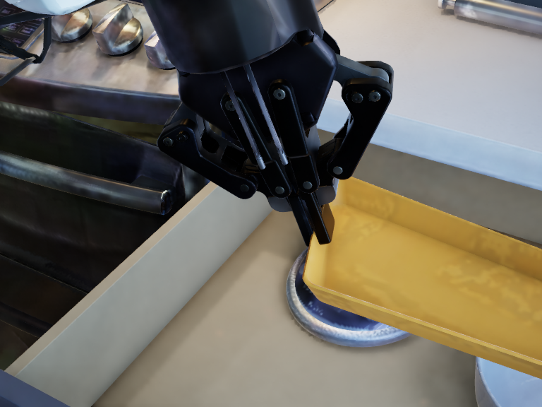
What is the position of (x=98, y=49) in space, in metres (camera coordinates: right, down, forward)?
(-0.189, -0.169, 0.794)

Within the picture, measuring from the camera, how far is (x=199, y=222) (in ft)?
2.37

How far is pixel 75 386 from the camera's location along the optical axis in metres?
0.62

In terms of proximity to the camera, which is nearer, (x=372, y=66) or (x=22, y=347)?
(x=372, y=66)

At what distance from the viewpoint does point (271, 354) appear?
0.69 metres

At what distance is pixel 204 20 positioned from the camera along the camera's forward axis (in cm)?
30.9

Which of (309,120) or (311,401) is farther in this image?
(311,401)

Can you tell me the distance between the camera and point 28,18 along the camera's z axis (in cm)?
37.2

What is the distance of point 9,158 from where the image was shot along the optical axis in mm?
893

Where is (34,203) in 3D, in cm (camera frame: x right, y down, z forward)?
(-33.3, -0.1, 102.3)

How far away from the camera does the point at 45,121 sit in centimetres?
90.7

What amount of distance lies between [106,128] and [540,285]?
0.59 meters

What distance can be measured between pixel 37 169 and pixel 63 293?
30.3 cm

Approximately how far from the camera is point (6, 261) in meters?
1.16

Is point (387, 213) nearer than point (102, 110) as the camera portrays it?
Yes

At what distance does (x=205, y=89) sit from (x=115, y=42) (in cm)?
44.7

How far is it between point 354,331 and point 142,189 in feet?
0.99

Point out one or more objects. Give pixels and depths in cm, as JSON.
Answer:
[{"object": "range knob", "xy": [127, 29], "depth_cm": 77.7}]
